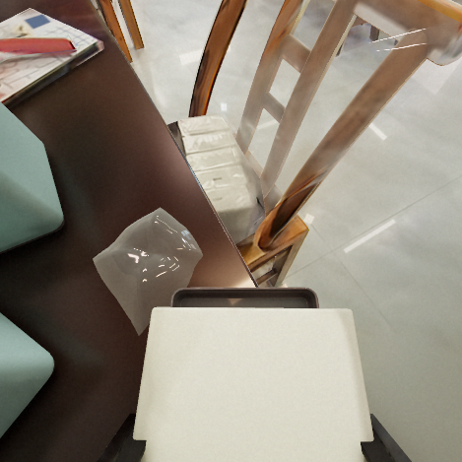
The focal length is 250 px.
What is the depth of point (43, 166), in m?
0.223
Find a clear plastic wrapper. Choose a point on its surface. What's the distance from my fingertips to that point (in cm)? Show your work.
Where the fingertips would meet: pixel (250, 416), depth ≈ 12.1 cm
Clear plastic wrapper: pixel (149, 241), depth ≈ 20.6 cm
Forward = object depth - fingertip depth = 20.6 - 12.1 = 8.5 cm
Right of the fingertips ≈ -7.9 cm
Down from the fingertips ≈ -8.2 cm
Total distance = √(forward² + right² + down²) = √(8.5² + (-7.9)² + (-8.2)²) = 14.2 cm
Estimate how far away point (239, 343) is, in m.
0.109
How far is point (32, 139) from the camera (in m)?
0.228
